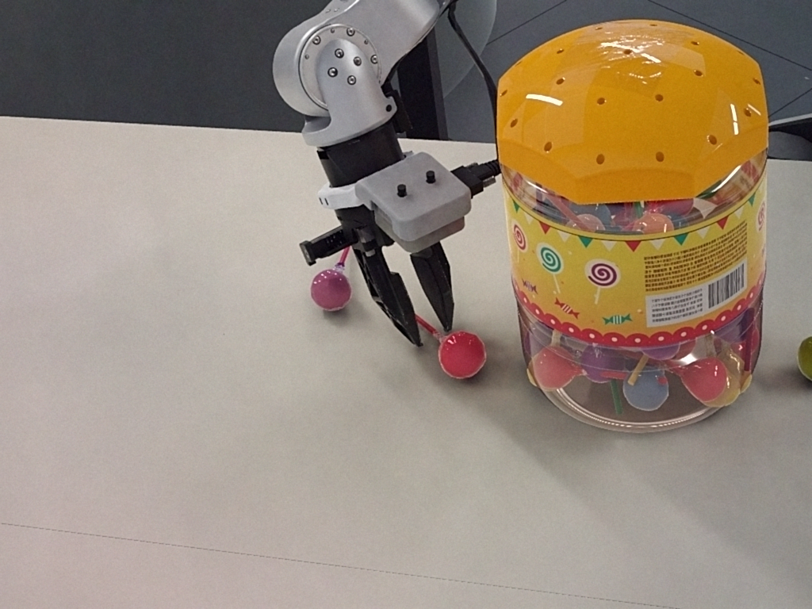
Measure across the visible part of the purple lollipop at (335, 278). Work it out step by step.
Real span ≈ 2.3 cm
Edges: (313, 278), (348, 278)
Span in the image = 348 - 313 = 35 px
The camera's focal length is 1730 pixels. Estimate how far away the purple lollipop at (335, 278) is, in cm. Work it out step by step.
Depth = focal length · real span / span in the image = 1730 · 2.3 / 35 = 113.7 cm
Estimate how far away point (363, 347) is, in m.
1.104
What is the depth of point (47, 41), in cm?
246.6
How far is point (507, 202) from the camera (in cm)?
96.3
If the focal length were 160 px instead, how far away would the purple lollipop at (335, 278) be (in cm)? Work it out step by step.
Depth = focal length · real span / span in the image = 160 · 2.3 / 35 = 10.5 cm
